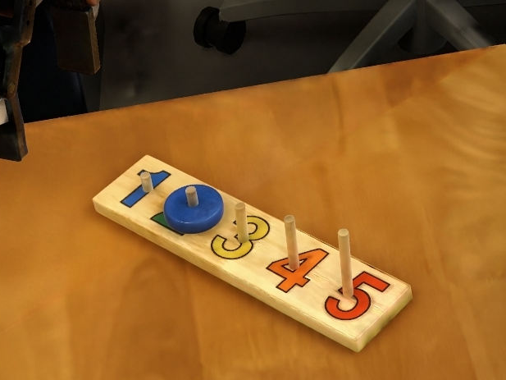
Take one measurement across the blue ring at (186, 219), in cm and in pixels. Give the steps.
Actual span ≈ 3.8 cm
Edge pixels: (163, 208), (223, 208)
Span in pixels = 223 - 163 = 60 px
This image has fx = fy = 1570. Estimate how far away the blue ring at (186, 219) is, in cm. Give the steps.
Depth = focal length · actual span / span in pixels = 1570 · 3.8 / 60 = 99.4 cm
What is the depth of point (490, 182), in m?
1.00
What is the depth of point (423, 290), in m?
0.94
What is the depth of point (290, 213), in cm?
100.4
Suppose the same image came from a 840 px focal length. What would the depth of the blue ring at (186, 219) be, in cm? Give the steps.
Depth = focal length · actual span / span in pixels = 840 · 3.8 / 60 = 53.2 cm
